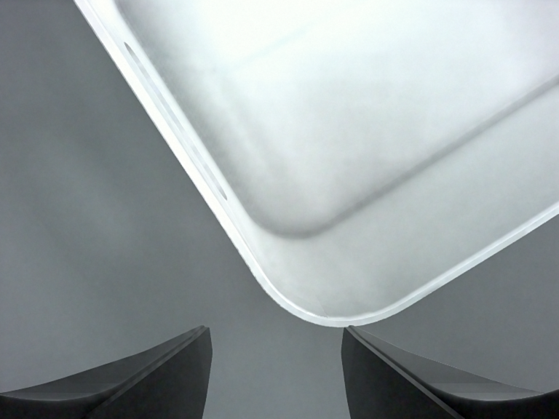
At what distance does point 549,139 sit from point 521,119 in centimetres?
3.4

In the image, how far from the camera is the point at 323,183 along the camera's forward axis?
255 mm

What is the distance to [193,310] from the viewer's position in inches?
10.13

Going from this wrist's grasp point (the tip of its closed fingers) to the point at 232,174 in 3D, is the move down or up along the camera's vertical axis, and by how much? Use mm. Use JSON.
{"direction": "up", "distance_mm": 54}

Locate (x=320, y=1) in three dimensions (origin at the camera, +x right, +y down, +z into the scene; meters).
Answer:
(0.021, -0.108, 0.237)

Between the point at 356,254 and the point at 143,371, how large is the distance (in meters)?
0.158

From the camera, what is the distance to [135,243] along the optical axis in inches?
9.64

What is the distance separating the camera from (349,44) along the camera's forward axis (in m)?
0.244

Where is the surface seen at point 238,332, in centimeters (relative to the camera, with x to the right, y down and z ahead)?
(-2.4, 7.1, 26.4)

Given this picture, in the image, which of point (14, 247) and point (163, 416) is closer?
point (163, 416)

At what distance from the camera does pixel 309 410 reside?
11.08 inches

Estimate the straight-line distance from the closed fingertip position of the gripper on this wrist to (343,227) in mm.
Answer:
130

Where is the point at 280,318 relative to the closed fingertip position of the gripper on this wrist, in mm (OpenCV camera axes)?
(1, 28, 140)

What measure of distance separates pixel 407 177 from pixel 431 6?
0.093 meters

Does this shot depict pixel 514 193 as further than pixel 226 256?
No

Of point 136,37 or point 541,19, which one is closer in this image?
point 136,37

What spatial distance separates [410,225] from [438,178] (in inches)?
1.61

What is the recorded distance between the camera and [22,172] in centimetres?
22.9

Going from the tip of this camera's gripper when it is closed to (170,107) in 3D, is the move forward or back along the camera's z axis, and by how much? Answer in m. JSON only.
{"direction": "forward", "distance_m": 0.061}

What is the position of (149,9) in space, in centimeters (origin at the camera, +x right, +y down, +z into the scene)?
(-6.3, -9.8, 22.4)

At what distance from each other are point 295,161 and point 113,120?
0.317 ft

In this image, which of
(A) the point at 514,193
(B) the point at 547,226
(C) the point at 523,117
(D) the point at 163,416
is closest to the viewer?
(D) the point at 163,416

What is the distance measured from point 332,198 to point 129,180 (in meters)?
0.110

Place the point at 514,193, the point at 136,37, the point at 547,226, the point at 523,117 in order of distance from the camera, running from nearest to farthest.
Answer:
the point at 514,193, the point at 136,37, the point at 523,117, the point at 547,226

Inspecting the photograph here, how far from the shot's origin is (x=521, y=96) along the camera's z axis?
26.6cm

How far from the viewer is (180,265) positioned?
25.1 centimetres

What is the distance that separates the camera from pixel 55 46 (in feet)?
0.727
